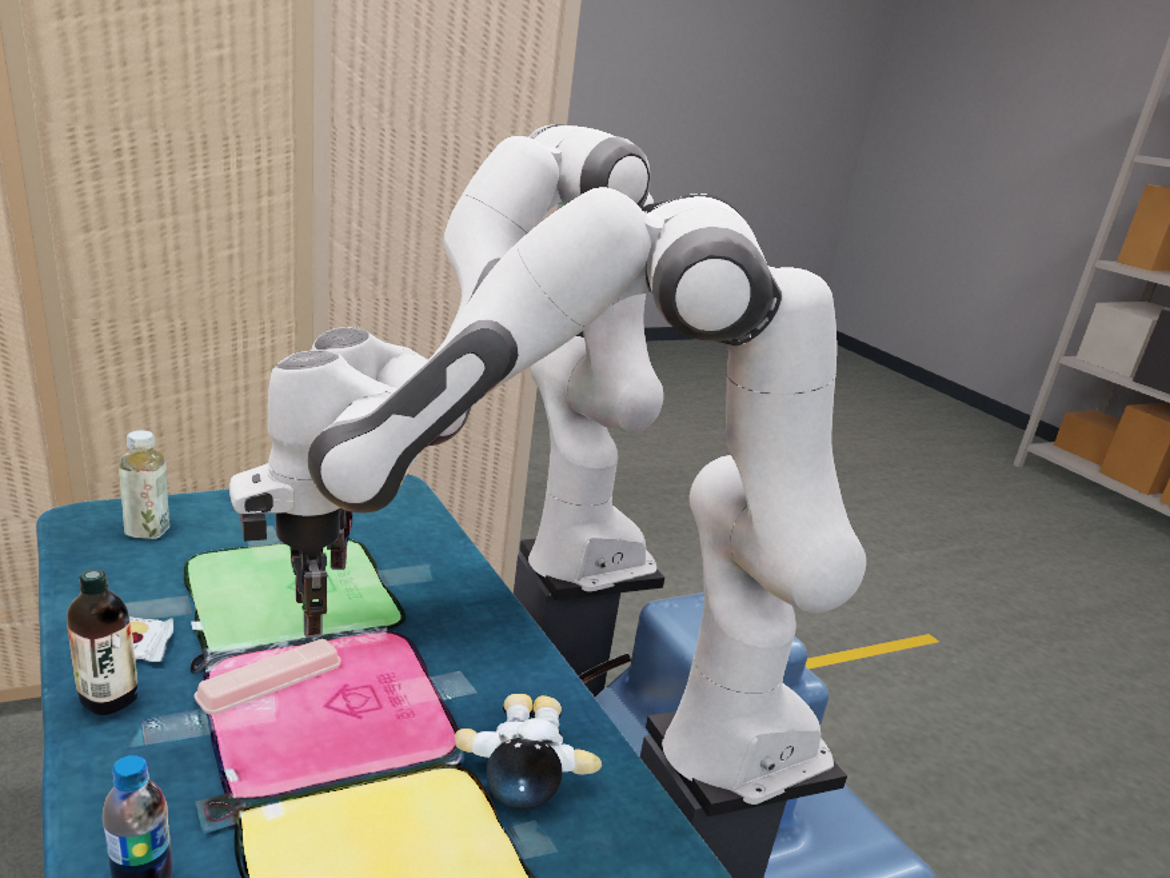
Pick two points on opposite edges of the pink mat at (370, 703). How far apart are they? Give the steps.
Physical size: about 35.4 cm
Edges: (210, 741), (468, 681)
Apparent size = sqrt((468 - 210)^2 + (741 - 681)^2) = 265 px
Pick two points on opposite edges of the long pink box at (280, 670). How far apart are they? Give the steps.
Physical size: about 19.6 cm
Edges: (197, 702), (336, 650)
Apparent size = sqrt((336 - 197)^2 + (702 - 650)^2) = 148 px
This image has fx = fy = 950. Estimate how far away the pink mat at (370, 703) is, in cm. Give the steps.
Depth = focal length * physical size / apparent size = 950 * 35.4 / 265 = 126.9 cm
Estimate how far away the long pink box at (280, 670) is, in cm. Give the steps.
Depth = focal length * physical size / apparent size = 950 * 19.6 / 148 = 125.8 cm
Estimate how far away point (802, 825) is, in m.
1.66
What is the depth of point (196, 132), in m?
1.82
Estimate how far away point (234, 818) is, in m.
1.08
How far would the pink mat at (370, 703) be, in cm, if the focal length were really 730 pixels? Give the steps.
Depth = focal length * physical size / apparent size = 730 * 35.4 / 265 = 97.5 cm
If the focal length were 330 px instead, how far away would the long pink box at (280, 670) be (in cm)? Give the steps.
Depth = focal length * physical size / apparent size = 330 * 19.6 / 148 = 43.7 cm
